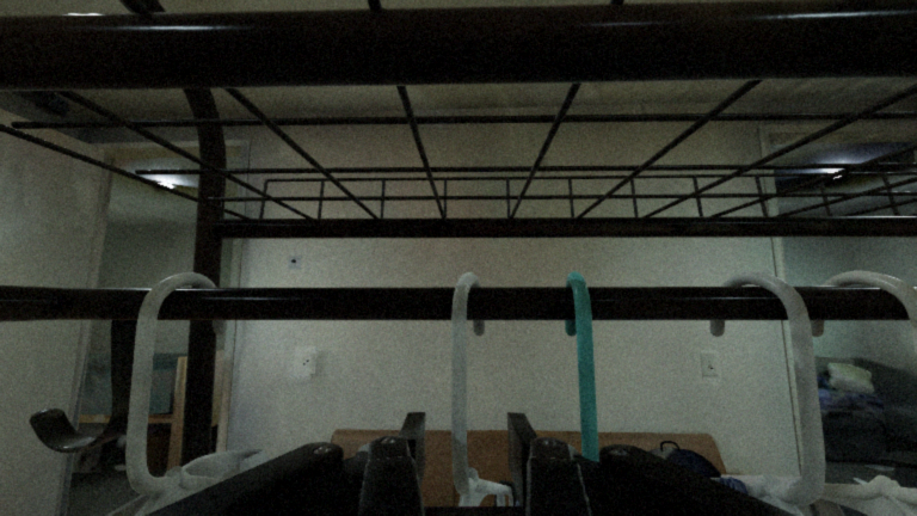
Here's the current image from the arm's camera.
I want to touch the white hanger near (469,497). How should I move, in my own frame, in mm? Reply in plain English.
The end effector reaches the white hanger near (469,497) with its fingertips after moving 2 mm right, 32 mm down and 17 mm forward.
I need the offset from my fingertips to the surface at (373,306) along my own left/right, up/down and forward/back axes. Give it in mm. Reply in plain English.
The displacement from the fingertips to the surface at (373,306) in the end-effector frame is 45 mm left, 55 mm up and 17 mm forward.
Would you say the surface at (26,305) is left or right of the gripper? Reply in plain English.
The surface at (26,305) is positioned to the gripper's left.
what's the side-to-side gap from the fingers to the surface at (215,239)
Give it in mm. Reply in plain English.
The side offset from the fingertips to the surface at (215,239) works out to 203 mm left.
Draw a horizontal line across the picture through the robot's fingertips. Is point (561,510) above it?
No.
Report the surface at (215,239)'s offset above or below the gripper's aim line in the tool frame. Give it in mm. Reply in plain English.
The vertical component of the surface at (215,239)'s offset from the gripper axis, in the wrist image, is 111 mm up.
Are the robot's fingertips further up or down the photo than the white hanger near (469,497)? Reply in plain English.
In the photo, the robot's fingertips appear further up.
